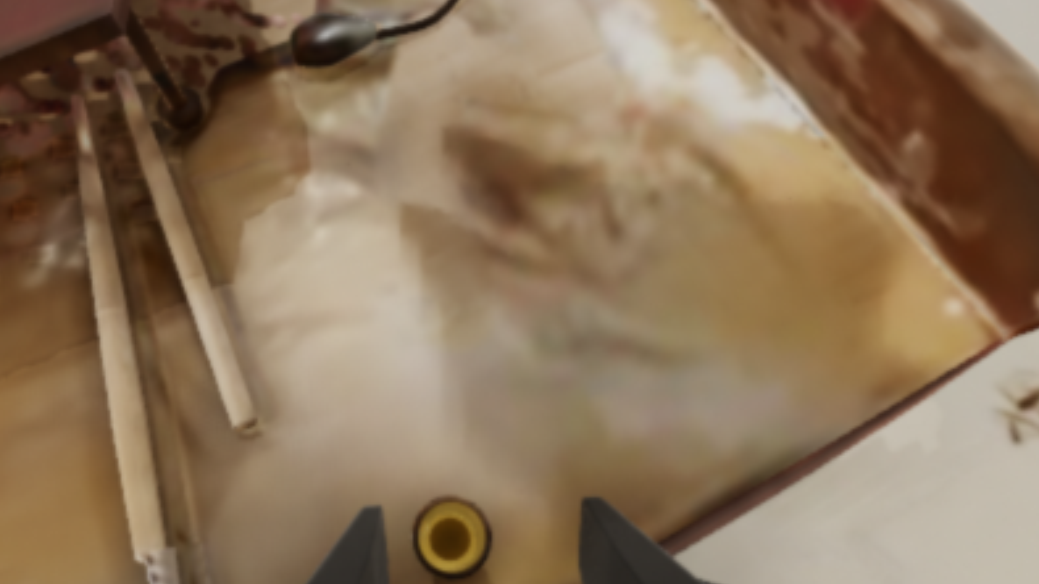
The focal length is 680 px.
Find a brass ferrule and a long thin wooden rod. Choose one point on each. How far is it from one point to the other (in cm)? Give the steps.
Brass ferrule: pixel (456, 535), depth ~ 14.5 cm
Long thin wooden rod: pixel (114, 327), depth ~ 15.9 cm
Gap across the image ~ 9.1 cm
Depth gap = 15.9 - 14.5 = 1.4 cm
Straight-line distance = sqrt(gap across the image**2 + depth gap**2) = sqrt(9.1**2 + 1.4**2) = 9.2 cm
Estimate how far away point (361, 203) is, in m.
0.176
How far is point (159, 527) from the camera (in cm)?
14.6
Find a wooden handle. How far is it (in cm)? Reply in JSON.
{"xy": [206, 316], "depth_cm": 16.0}
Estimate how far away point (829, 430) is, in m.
0.154
